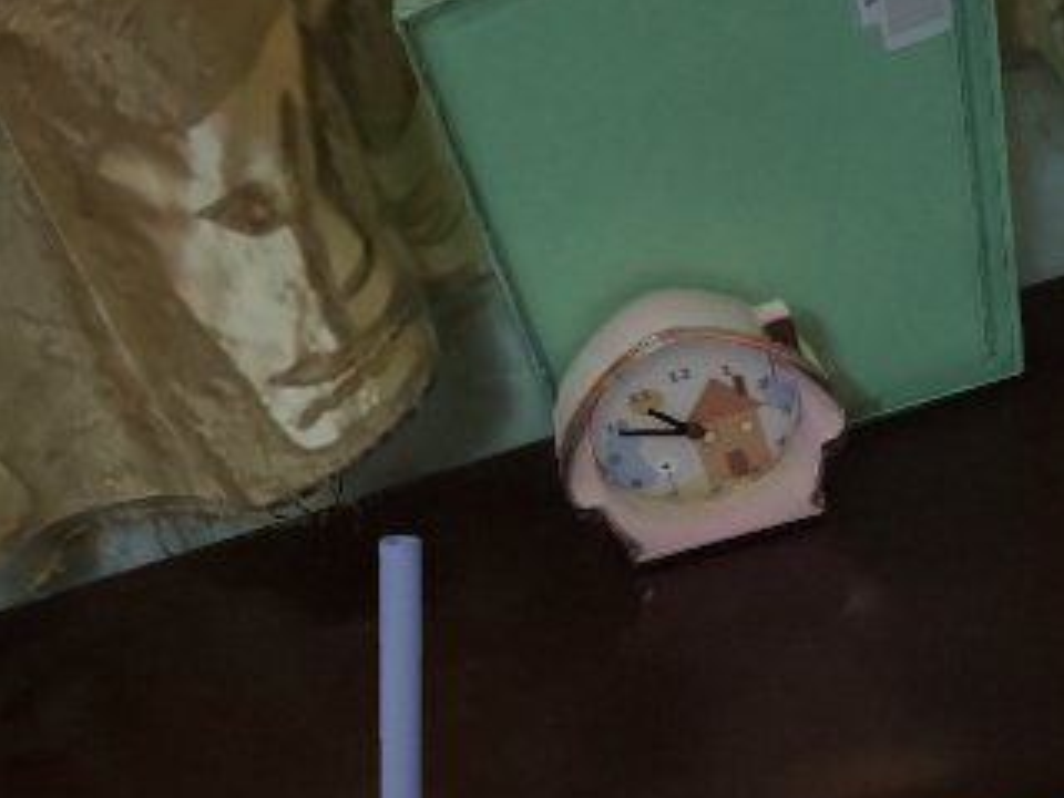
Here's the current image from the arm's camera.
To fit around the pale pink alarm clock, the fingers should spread 108mm.
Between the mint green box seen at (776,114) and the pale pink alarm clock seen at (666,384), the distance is 110mm.
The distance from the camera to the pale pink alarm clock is 417mm.
